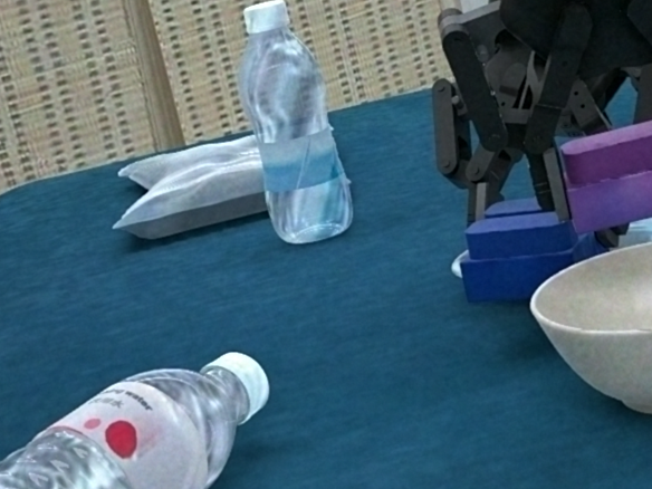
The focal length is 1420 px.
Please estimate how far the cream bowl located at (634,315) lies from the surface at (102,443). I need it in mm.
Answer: 259 mm.
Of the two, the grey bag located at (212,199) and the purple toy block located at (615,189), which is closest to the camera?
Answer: The purple toy block.
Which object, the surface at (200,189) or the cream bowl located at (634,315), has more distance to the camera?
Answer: The surface at (200,189).
